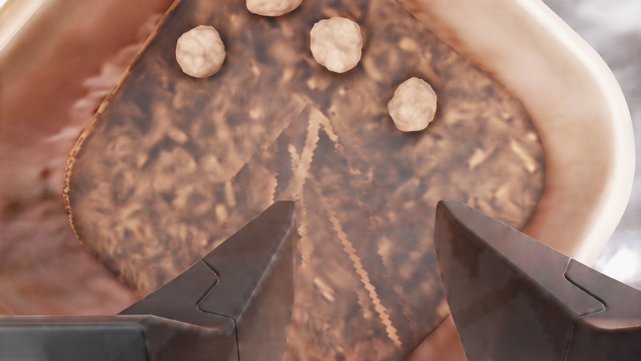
The spot at (365,50) sideways from the fingers: how far? Use m. Return JSON. Count right as positive. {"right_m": 0.010}
The spot at (51,159) sideways from the fingers: how far? Use m. Return JSON. Count right as positive. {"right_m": -0.122}
The spot at (139,20) sideways from the fingers: how far? Use m. Return JSON. Positive means right. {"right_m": -0.083}
For the hand to aim right at the spot at (139,20), up or down according to its camera? Return JSON. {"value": "up"}
need the TCP aimed at the spot at (365,50), camera frame up or down? Return JSON. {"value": "up"}
Still short of the spot at (139,20) after the jaws advance 0.3 m straight ahead? Return JSON. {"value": false}
